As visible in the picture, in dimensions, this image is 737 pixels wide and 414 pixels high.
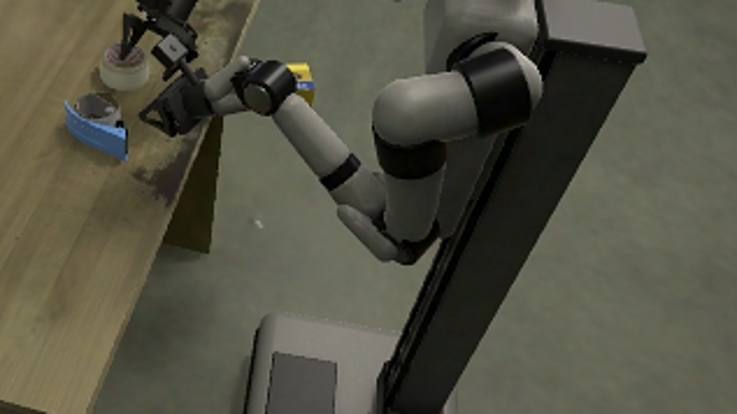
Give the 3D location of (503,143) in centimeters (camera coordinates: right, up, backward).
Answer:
(18.5, 8.9, -121.5)

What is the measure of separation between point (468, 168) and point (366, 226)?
16.5cm

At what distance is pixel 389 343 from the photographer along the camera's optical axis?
199.3 cm

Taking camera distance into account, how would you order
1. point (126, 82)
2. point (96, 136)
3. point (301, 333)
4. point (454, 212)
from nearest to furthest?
point (454, 212), point (96, 136), point (126, 82), point (301, 333)

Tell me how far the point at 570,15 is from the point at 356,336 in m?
1.048

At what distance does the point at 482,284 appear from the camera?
4.777ft

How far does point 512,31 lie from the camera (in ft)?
3.416

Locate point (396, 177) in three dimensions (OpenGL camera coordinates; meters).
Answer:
(0.033, 0.036, -1.045)

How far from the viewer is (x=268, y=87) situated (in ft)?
3.788

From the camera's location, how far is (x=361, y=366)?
6.336ft

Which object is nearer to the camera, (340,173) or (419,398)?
(340,173)

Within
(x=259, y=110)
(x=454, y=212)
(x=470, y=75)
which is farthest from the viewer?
(x=454, y=212)

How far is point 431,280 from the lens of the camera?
5.164 ft

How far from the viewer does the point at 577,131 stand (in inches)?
47.59

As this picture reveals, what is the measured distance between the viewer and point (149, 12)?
1.411 metres

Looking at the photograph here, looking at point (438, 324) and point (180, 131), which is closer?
point (180, 131)

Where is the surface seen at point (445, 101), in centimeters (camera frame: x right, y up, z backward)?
(8.6, 12.1, -98.1)

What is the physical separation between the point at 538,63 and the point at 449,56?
0.146m

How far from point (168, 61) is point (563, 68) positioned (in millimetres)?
551

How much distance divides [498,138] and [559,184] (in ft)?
0.449

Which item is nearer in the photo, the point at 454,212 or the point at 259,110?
the point at 259,110

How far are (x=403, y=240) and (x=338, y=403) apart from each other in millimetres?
780

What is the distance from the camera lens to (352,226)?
1.214 meters
